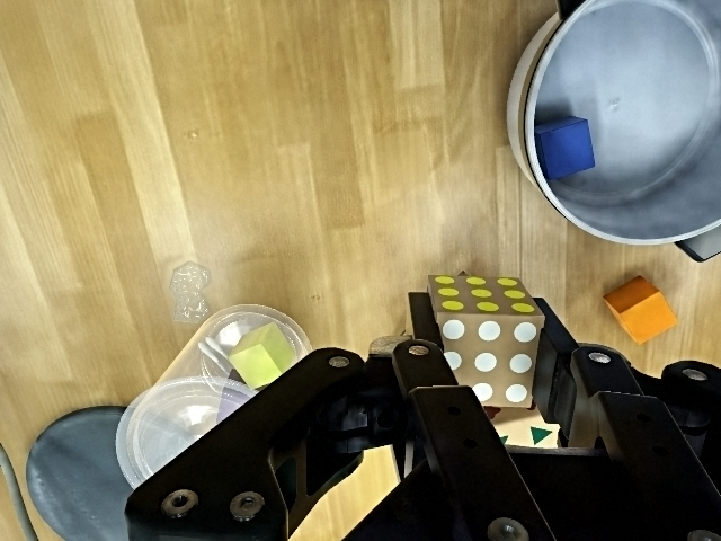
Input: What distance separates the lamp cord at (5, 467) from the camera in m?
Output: 0.357 m
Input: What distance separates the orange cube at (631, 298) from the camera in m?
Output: 0.310 m
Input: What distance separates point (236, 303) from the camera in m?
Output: 0.340 m
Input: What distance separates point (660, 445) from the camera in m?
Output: 0.084 m
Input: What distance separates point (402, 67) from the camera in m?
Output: 0.286 m
